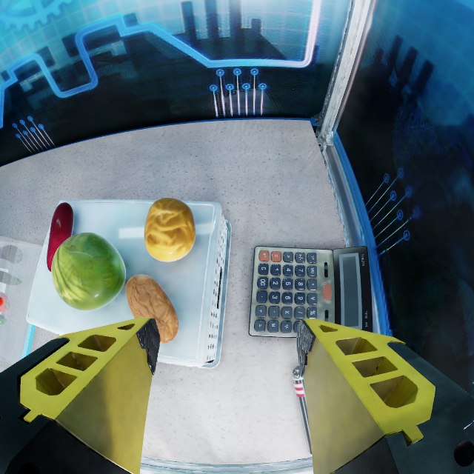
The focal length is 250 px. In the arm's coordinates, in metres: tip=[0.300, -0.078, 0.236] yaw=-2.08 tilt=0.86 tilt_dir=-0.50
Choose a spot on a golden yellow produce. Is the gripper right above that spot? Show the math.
Golden yellow produce: pixel (166, 224)
Where the gripper would land: (238, 337)
Error right in the image: about -0.080 m
Error up in the image: about 0.123 m
Image right, in the arm's axes = (cos(yaw), sin(yaw)) = (cos(-2.08), sin(-2.08)) = (-0.487, -0.873)
Image up, in the arm's axes = (-sin(yaw), cos(yaw)) = (0.873, -0.487)
Move = error right * image right + error up * image up = -0.080 * (-0.487, -0.873) + 0.123 * (0.873, -0.487) = (0.146, 0.010) m
New position = tip + move = (0.300, -0.078) + (0.146, 0.010) = (0.446, -0.068) m
Length of the move = sqrt(0.146^2 + 0.010^2) = 0.146 m
Lined up (within 0.02 m)? 0.146 >= 0.02, so no
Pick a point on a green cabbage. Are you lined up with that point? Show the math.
Green cabbage: pixel (84, 278)
Where the gripper would land: (238, 337)
Error right in the image: about -0.167 m
Error up in the image: about 0.050 m
Image right, in the arm's axes = (cos(yaw), sin(yaw)) = (cos(-2.08), sin(-2.08)) = (-0.487, -0.873)
Image up, in the arm's axes = (-sin(yaw), cos(yaw)) = (0.873, -0.487)
Move = error right * image right + error up * image up = -0.167 * (-0.487, -0.873) + 0.050 * (0.873, -0.487) = (0.125, 0.121) m
New position = tip + move = (0.300, -0.078) + (0.125, 0.121) = (0.425, 0.043) m
Length of the move = sqrt(0.125^2 + 0.121^2) = 0.174 m
Lined up (within 0.02 m)? 0.174 >= 0.02, so no
